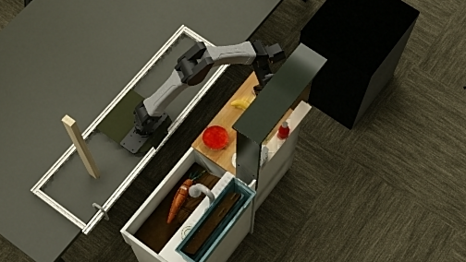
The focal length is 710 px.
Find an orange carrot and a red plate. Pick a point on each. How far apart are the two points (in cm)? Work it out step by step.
Orange carrot: at (177, 200), depth ≈ 261.2 cm
Red plate: at (214, 136), depth ≈ 262.4 cm
Offset in the image plane ≈ 27.1 cm
Depth offset = 262.4 − 261.2 = 1.2 cm
Total distance = √(offset in the image plane² + depth offset²) = √(27.1² + 1.2²) = 27.1 cm
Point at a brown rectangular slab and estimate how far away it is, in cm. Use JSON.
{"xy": [208, 230], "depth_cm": 232.8}
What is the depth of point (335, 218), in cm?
312.0
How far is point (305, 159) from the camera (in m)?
3.22
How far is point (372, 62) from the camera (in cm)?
282.4
